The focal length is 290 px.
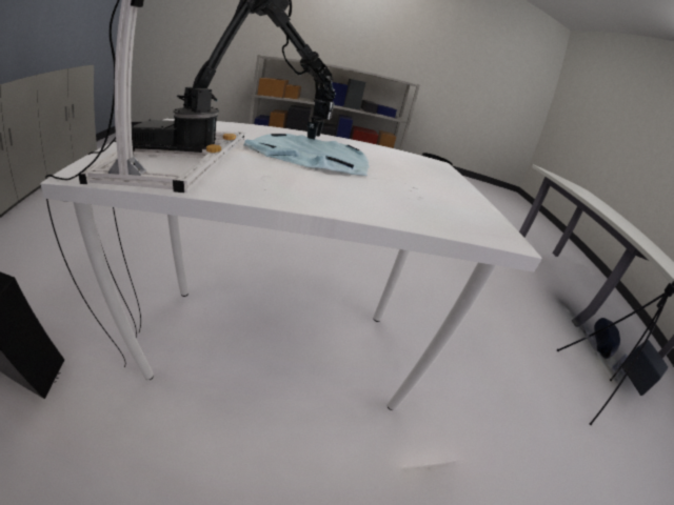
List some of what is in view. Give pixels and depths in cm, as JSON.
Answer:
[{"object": "light blue cloth", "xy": [310, 148], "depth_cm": 68.9}]

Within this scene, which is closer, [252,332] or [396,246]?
[396,246]

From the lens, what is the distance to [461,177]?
803 millimetres

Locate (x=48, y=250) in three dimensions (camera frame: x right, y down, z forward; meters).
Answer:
(-1.663, -0.009, 1.097)

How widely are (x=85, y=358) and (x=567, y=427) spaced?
2034 mm

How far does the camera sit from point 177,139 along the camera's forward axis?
1.666 feet

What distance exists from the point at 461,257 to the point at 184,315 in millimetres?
1063

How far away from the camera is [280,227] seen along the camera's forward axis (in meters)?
0.423

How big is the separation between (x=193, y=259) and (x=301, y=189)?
1.110 meters

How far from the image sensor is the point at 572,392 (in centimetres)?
102.6

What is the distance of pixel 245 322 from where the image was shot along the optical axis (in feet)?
3.669

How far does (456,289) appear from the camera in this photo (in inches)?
62.11

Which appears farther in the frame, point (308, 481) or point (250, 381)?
point (250, 381)

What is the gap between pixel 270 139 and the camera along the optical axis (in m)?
0.709

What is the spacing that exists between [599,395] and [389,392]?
4.263ft

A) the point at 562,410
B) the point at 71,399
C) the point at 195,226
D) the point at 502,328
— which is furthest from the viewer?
the point at 195,226

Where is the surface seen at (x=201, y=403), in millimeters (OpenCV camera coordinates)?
(-441, 493, 792)

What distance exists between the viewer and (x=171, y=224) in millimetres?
935
